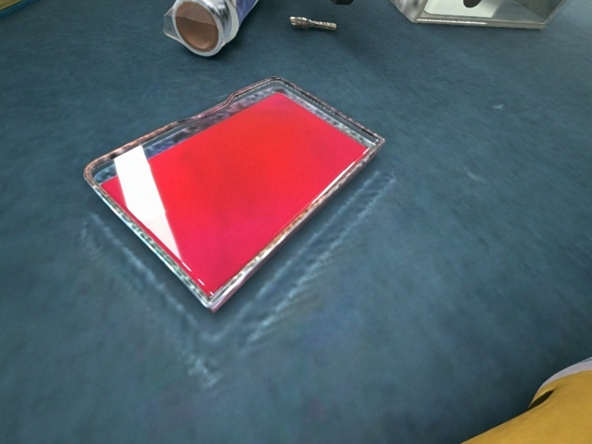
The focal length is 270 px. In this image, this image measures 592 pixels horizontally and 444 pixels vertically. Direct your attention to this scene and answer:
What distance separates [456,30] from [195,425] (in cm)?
41.5

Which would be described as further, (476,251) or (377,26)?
(377,26)

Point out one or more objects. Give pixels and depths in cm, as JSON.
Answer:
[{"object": "silver keys", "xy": [304, 21], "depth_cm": 23.7}, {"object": "flat red case", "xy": [220, 165], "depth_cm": 12.4}]

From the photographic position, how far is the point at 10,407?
7.7 cm

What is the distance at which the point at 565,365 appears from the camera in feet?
0.355

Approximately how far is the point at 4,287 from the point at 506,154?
0.270 m

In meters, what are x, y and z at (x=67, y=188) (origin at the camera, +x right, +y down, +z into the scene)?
(-0.101, -0.015, 0.120)

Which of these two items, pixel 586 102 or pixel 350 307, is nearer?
pixel 350 307

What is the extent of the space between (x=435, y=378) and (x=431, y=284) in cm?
3.8

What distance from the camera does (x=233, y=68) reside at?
194 mm

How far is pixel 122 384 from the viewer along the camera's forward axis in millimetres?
84

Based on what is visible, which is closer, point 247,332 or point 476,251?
point 247,332

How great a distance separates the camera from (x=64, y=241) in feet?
0.348

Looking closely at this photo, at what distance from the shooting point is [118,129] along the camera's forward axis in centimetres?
14.4

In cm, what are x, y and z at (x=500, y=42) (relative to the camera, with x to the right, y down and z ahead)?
(23.2, -20.4, 30.6)

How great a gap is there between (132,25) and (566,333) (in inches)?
12.81

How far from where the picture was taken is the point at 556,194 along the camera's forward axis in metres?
0.168

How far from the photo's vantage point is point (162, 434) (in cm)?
7.9
